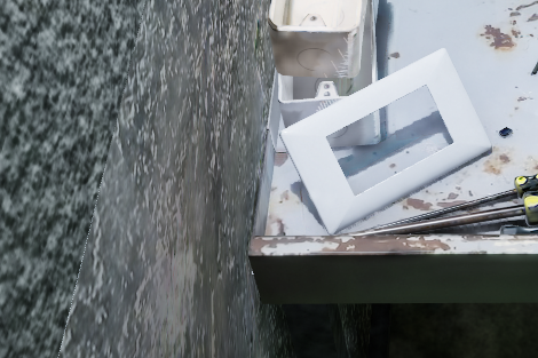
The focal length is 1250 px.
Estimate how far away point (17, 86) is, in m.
0.39
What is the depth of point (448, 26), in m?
0.86
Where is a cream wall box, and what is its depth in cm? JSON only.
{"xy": [305, 33], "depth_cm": 74.1}
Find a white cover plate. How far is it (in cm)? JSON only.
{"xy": [311, 157], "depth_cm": 74.5}
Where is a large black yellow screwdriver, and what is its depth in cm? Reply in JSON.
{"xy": [533, 207], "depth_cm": 72.9}
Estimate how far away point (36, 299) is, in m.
0.41
